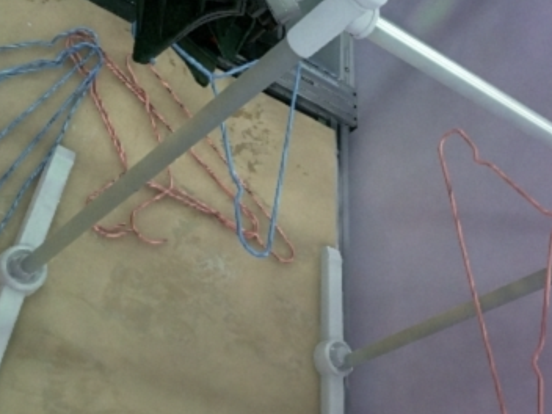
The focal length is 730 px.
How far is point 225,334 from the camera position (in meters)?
1.026

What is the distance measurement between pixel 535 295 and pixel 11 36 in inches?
30.65

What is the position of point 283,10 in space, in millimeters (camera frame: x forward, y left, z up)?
(694, -7, 187)

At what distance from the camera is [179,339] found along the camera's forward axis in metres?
0.976

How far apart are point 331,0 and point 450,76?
0.118m

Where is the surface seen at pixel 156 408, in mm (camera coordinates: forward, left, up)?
(916, 149, -250)

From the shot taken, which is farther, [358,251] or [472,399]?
[358,251]

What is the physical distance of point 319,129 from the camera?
133.7 centimetres

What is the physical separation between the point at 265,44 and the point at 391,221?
0.376 m

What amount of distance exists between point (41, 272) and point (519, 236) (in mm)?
626

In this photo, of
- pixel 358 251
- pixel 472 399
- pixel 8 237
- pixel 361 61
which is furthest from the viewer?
pixel 361 61

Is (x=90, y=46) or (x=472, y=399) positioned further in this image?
(x=90, y=46)

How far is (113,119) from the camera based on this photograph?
3.440ft

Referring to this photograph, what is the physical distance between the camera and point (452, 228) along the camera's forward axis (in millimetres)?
1116

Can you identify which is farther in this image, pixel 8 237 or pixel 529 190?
pixel 529 190

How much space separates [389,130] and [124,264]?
579 mm

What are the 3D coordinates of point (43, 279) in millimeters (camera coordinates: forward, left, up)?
(857, 274, -86)

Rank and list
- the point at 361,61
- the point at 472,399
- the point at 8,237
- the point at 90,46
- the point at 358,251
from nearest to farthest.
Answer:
the point at 8,237, the point at 472,399, the point at 90,46, the point at 358,251, the point at 361,61

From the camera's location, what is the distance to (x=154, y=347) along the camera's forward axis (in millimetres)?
948

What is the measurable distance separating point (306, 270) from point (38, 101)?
0.487m

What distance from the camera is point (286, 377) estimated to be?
41.95 inches

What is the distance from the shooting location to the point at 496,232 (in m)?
1.044

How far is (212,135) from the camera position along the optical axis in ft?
3.809
